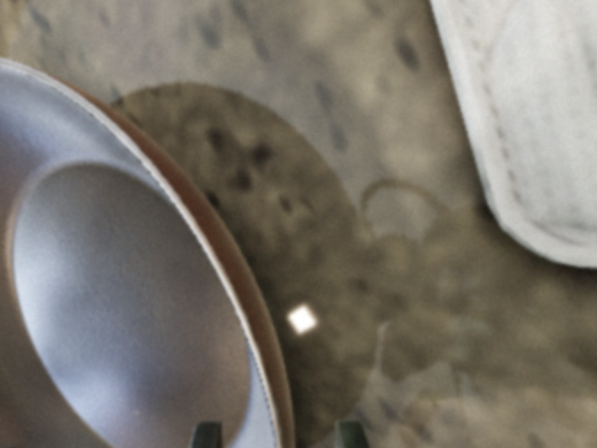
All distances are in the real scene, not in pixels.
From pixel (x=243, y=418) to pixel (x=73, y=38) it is 15 cm.
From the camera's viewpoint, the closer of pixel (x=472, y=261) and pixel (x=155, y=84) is pixel (x=472, y=261).
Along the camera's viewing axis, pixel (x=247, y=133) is 12 cm out.
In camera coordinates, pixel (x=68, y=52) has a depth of 15 cm.
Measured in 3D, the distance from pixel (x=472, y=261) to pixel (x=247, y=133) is 7 cm.
